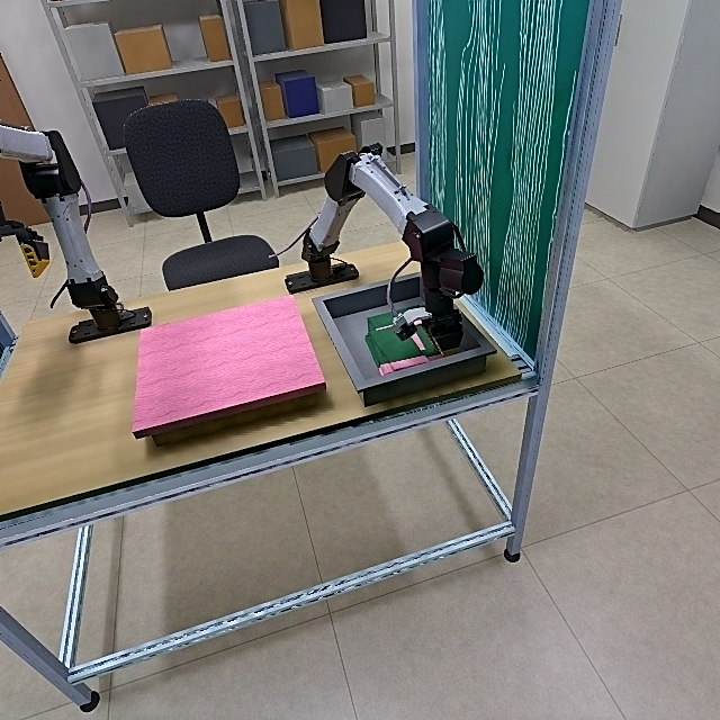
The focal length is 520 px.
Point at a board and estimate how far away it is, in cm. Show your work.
Location: (253, 342)
Edges: (135, 391), (311, 345)
Span in pixels = √((311 - 135)² + (391 - 345)²) = 182 px
Real span ≈ 36.0 cm
Depth = focal length · real span / span in pixels = 520 · 36.0 / 182 = 102.9 cm
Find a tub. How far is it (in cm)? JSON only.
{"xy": [354, 303], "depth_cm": 126.9}
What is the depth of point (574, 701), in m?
1.25
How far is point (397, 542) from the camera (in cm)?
162.1
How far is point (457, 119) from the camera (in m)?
1.22
